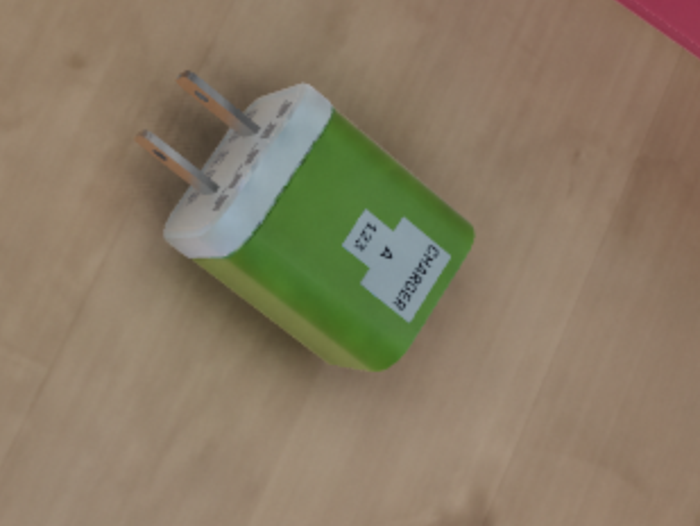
Q1. how far away is point (19,438) from the camera in this shot
A1. approx. 218 millimeters

Q2. Between point (202,223) and point (667,159), which is at greater depth?
A2. point (667,159)

Q3. Could you estimate how far point (55,12) is from the camera?
A3. approx. 221 millimeters

Q4. How far back from the lens is point (216,250)?
A4. approx. 208 millimeters

Q5. How long would a straight line from point (55,12) to point (80,78) be?
A5. approx. 12 millimeters

Q6. Find out if point (195,202) is farther than 130 millimeters from the camera
Return a boolean.
A6. true

Q7. Kindly provide the distance between point (202,223) and point (667,159).
A7. approx. 117 millimeters

